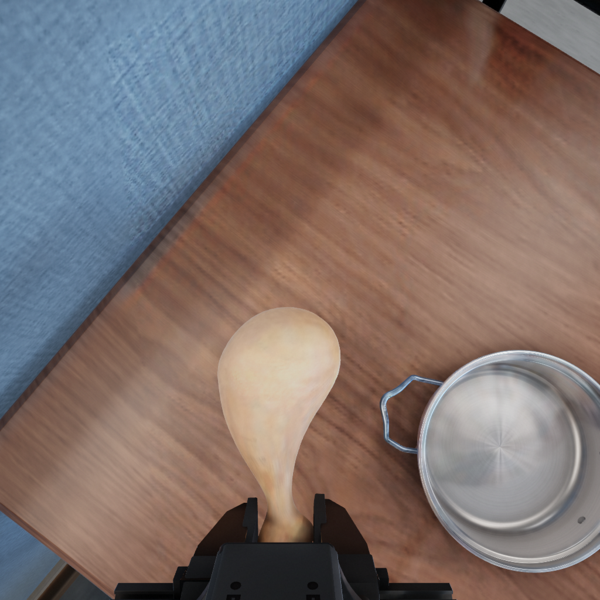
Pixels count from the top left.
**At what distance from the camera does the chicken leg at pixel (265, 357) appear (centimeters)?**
Estimated at 16.3 cm.

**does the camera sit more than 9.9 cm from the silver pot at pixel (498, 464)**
Yes

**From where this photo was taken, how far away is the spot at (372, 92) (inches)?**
The camera is 10.8 in from the spot at (372, 92).

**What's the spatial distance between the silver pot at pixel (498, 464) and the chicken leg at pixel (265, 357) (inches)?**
Close to 6.0 in.

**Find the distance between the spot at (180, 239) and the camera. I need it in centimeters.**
The camera is 26.4 cm from the spot at (180, 239).

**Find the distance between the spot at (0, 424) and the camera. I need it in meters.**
The spot at (0, 424) sits about 0.254 m away.

